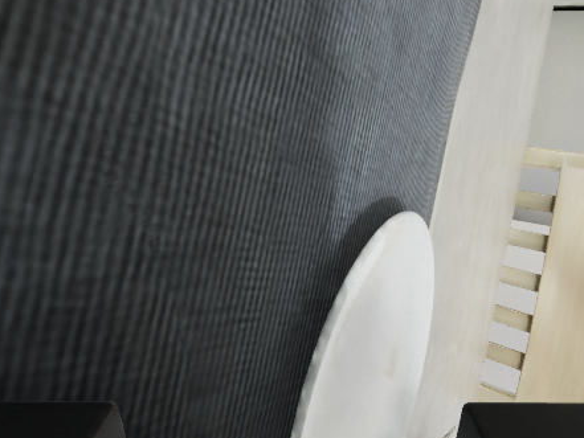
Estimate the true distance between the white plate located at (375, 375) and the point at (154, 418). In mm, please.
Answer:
Roughly 115 mm.
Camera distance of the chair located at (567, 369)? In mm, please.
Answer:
Depth: 746 mm.
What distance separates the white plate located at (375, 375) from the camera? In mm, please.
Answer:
Somewhere near 201 mm.
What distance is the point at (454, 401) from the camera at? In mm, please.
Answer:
I'd say 496 mm.
